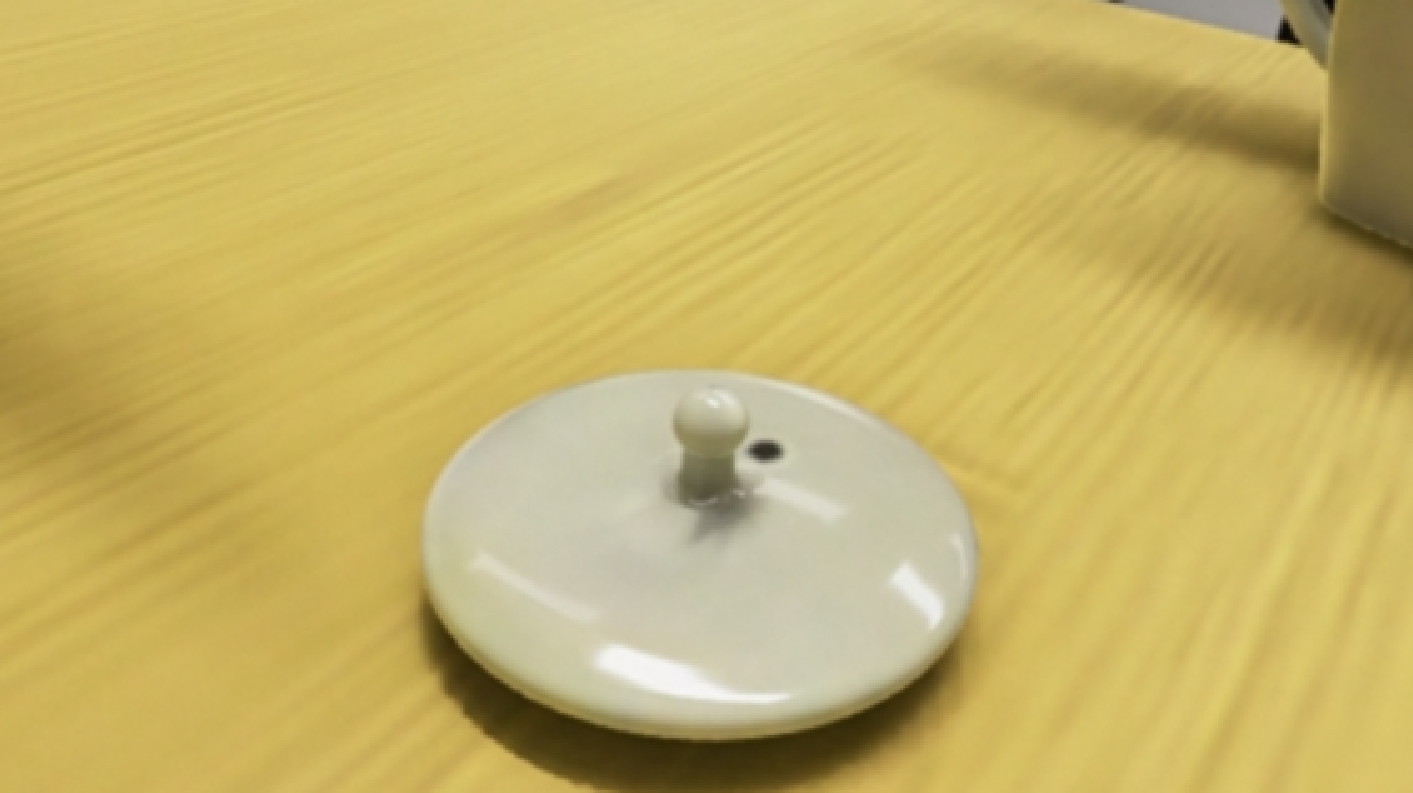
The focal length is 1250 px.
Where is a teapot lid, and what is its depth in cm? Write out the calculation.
Pixel: (681, 586)
Opposite edges: (420, 554), (977, 554)
Span in pixels = 977 - 420 = 557 px
True span ≈ 5.5 cm
Depth = focal length × true span / span in pixels = 1250 × 5.5 / 557 = 12.3 cm
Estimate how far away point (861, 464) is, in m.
0.13
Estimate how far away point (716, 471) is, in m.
0.12
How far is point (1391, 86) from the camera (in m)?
0.21
